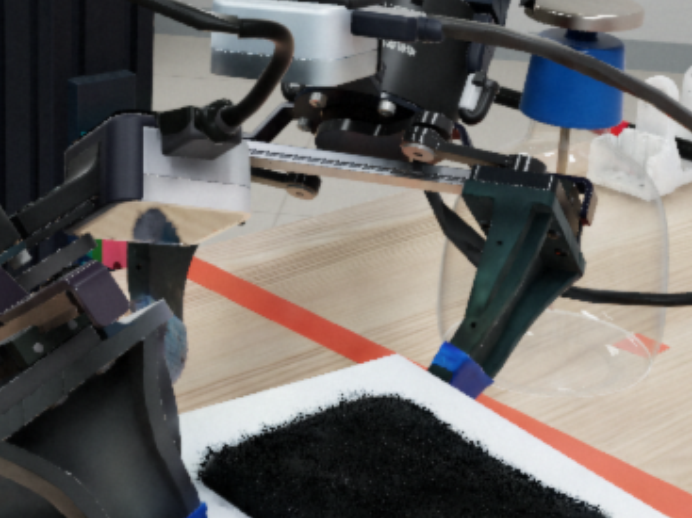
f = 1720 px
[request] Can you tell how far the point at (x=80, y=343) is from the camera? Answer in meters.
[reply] 0.414
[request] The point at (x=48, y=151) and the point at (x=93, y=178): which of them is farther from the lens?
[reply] point at (x=48, y=151)
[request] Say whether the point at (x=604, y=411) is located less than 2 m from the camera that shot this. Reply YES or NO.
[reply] YES.
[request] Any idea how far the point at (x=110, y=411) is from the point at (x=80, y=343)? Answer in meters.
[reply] 0.024
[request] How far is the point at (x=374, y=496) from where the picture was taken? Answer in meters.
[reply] 0.446
